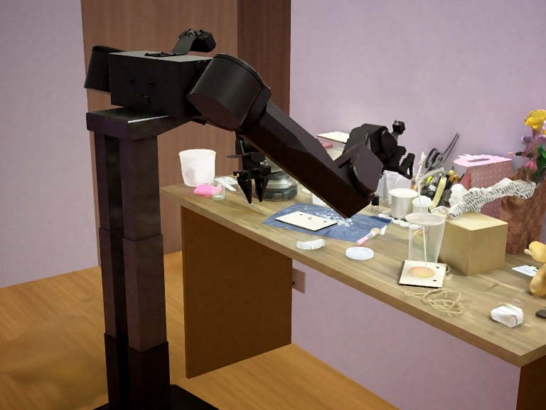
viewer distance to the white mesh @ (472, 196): 1.79 metres
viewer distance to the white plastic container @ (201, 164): 2.44 metres
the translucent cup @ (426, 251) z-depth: 1.68 metres
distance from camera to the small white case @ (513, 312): 1.49 metres
